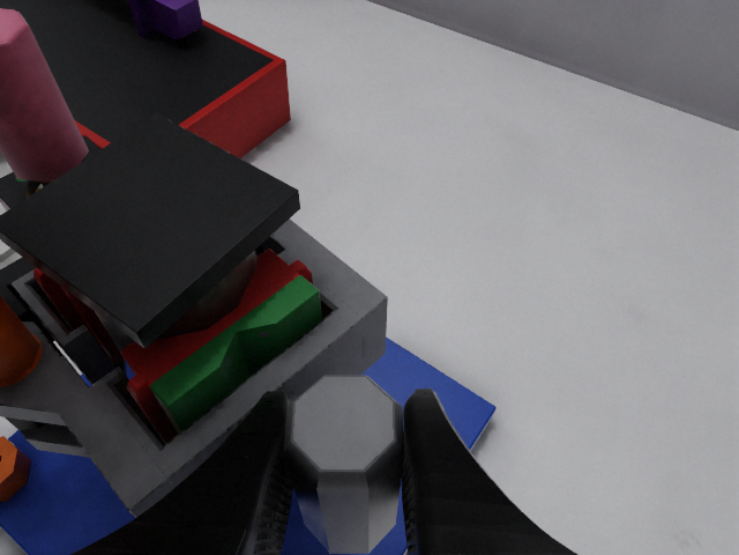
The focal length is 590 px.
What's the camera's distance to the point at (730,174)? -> Roughly 351 mm
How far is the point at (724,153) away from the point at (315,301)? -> Roughly 329 mm
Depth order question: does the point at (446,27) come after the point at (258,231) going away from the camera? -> Yes
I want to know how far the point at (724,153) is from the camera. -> Roughly 362 mm
